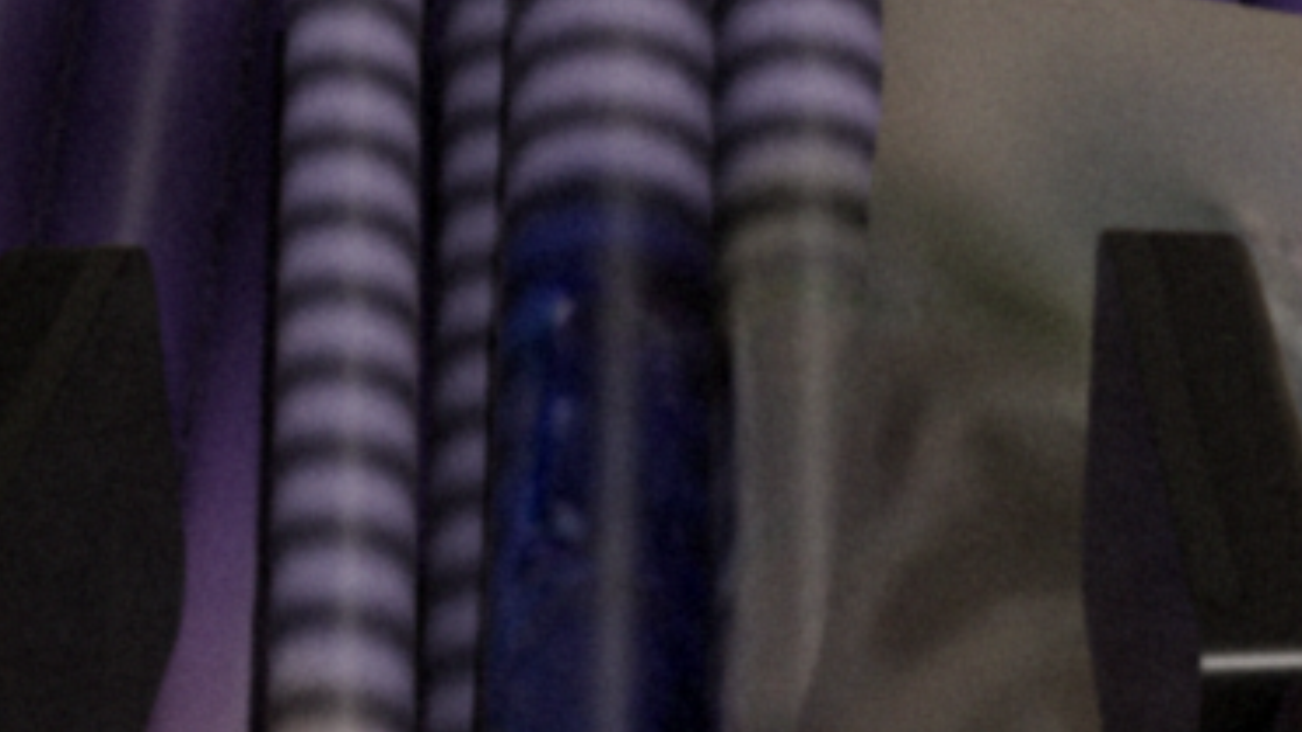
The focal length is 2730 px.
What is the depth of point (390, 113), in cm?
21.3
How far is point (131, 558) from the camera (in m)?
0.13
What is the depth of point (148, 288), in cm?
13.2
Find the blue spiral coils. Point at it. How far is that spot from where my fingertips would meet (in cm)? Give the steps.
Where the fingertips would meet: pixel (631, 380), depth ≈ 13.8 cm
Blue spiral coils: pixel (691, 278), depth ≈ 20.5 cm
Ahead = object depth − fingertip depth = 20.5 − 13.8 = 6.7 cm
Right of the fingertips ≈ 0.0 cm
Down from the fingertips ≈ -0.3 cm
Distance = √(ahead² + right² + down²) = √(6.7² + 0.0² + (-0.3)²) = 6.7 cm
